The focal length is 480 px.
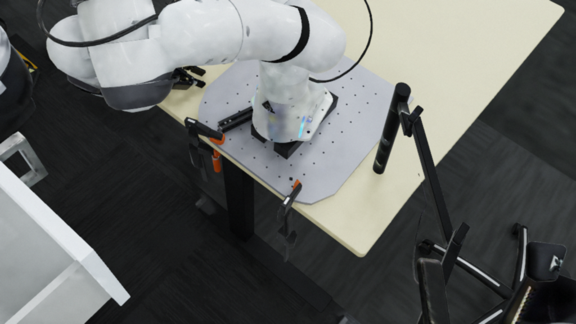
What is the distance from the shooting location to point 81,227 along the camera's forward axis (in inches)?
76.11

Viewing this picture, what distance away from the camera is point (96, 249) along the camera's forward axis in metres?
1.892

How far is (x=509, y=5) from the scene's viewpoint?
159.7cm

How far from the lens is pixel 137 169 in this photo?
208.0 centimetres

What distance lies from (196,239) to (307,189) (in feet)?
2.890

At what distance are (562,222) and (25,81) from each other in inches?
92.62

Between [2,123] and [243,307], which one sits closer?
[243,307]

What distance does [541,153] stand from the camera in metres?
2.253

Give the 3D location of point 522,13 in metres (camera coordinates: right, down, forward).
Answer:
(0.766, -0.487, 1.583)

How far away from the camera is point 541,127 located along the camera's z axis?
2328 mm

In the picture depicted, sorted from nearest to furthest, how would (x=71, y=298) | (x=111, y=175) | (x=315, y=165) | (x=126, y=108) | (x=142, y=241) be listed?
(x=71, y=298), (x=126, y=108), (x=315, y=165), (x=142, y=241), (x=111, y=175)

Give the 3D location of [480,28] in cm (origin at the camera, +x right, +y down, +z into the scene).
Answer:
(61.0, -42.4, 153.6)

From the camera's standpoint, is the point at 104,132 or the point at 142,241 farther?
the point at 104,132

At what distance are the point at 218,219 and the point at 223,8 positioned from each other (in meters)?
1.347

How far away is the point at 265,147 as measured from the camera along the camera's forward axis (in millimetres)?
1259

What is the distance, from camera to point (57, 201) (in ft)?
6.506

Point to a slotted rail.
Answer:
(229, 124)

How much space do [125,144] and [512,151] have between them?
1.764 m
